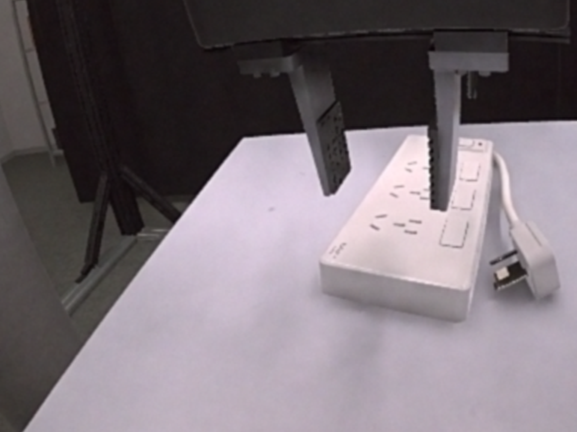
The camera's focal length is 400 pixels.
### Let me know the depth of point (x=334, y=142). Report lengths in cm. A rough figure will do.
17 centimetres.

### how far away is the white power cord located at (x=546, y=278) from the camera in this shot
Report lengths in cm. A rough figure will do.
18 centimetres.

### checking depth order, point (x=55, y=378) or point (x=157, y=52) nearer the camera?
Point (x=55, y=378).

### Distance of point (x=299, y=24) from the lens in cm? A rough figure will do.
12 centimetres.

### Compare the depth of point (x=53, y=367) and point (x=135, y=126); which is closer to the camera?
Point (x=53, y=367).

